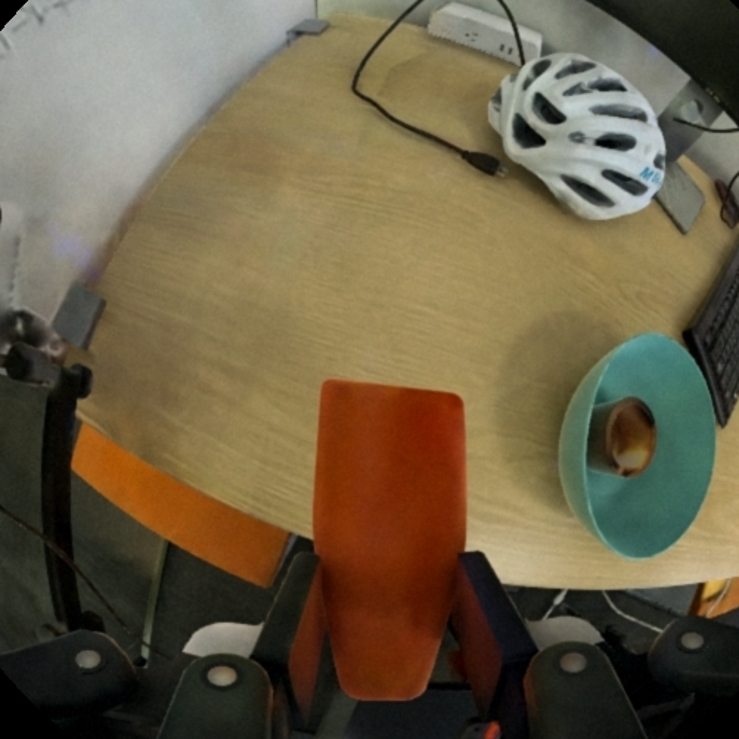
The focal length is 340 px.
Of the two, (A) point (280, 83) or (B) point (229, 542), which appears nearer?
(A) point (280, 83)

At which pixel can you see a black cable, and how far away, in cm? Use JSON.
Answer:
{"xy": [491, 165], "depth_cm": 28.2}

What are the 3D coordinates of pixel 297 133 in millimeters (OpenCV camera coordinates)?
(-78, -246, 293)

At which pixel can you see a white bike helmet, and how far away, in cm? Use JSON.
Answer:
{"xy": [587, 149], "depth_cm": 21.2}

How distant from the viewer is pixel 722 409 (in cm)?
24.4

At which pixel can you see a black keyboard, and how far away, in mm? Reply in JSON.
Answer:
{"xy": [727, 365], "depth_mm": 247}

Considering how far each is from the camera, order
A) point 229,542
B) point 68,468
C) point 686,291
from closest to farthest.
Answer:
point 68,468, point 686,291, point 229,542

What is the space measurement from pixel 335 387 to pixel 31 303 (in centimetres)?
32.7

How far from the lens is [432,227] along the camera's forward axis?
0.28 m

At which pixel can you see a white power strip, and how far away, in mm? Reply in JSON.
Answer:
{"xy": [460, 31], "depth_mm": 326}

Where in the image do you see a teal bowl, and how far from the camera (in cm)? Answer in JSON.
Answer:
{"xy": [611, 518], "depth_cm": 22.0}

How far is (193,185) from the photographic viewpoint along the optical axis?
0.902ft

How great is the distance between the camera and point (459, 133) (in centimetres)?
30.5

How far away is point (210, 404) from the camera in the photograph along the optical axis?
0.24 m

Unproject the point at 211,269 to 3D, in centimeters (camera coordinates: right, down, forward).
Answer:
(-13.4, -8.3, 25.8)

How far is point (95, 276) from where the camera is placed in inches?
10.81

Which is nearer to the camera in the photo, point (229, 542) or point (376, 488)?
point (376, 488)

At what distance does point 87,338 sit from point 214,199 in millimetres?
176

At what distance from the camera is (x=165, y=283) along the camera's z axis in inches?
9.98

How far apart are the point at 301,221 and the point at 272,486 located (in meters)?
0.21

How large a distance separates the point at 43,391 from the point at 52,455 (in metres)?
1.30

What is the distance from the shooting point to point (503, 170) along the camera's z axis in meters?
0.28
